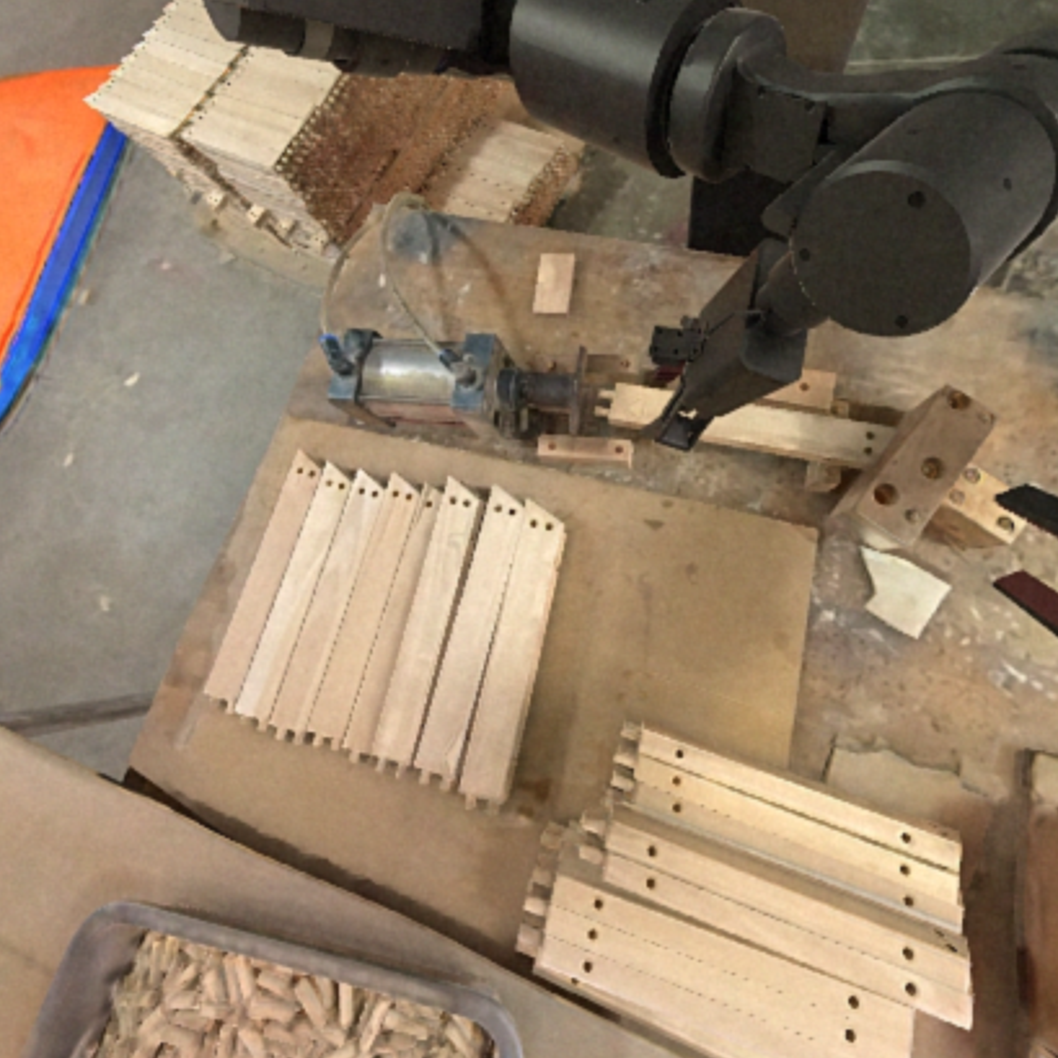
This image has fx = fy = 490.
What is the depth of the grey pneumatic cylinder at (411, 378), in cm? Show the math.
Real span ≈ 19.7 cm
Endpoints: (334, 371), (516, 388)
Apparent span = √((516 − 334)² + (388 − 371)²) = 183 px
Distance = focal length × real span / apparent span = 490 × 19.7 / 183 = 52.7 cm
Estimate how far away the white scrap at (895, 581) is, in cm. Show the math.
Real span ≈ 6.7 cm
Endpoints: (875, 618), (907, 561)
Apparent span = √((907 − 875)² + (618 − 561)²) = 65 px
Distance = focal length × real span / apparent span = 490 × 6.7 / 65 = 50.5 cm
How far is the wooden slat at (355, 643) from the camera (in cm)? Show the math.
Real span ≈ 29.2 cm
Endpoints: (322, 744), (409, 481)
Apparent span = √((409 − 322)² + (744 − 481)²) = 277 px
Distance = focal length × real span / apparent span = 490 × 29.2 / 277 = 51.7 cm
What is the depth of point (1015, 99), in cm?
14.5
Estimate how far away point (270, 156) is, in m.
1.051
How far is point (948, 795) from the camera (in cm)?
45.2
